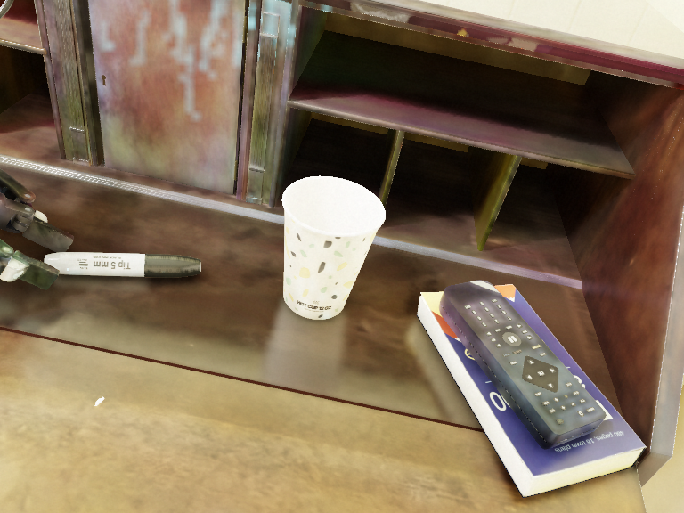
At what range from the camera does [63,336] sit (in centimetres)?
46.1

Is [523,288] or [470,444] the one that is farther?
[523,288]

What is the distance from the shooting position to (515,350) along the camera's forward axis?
46.0 centimetres

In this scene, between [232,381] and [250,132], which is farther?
[250,132]

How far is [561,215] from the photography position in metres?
0.738

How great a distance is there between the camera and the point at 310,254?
0.468 meters

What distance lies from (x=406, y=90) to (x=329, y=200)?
0.197m

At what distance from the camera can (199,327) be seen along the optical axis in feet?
1.619

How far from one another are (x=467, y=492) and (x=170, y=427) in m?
0.228

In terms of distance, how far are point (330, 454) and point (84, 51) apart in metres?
0.453

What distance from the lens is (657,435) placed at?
1.490ft

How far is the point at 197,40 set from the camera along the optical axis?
0.543 m

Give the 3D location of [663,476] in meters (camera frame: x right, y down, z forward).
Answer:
(0.647, 0.443, 1.136)

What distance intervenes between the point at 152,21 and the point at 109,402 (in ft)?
1.155

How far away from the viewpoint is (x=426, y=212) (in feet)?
2.268

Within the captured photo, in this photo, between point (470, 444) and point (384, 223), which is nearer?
point (470, 444)

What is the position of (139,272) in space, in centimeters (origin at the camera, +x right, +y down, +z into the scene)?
(-18.7, 1.4, 51.9)
